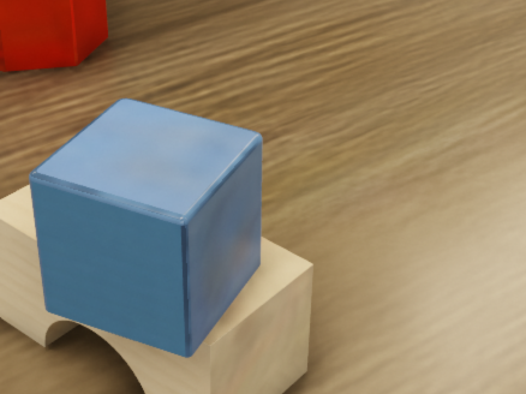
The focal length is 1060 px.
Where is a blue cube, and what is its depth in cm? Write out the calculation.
Pixel: (109, 234)
Opposite edges: (114, 333), (173, 109)
Apparent size = √((173 - 114)² + (333 - 109)²) = 232 px
Actual size ≈ 4.1 cm
Distance = focal length × actual size / apparent size = 1060 × 4.1 / 232 = 18.7 cm
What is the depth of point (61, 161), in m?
0.176
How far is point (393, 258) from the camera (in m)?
0.255
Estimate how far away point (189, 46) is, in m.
0.340
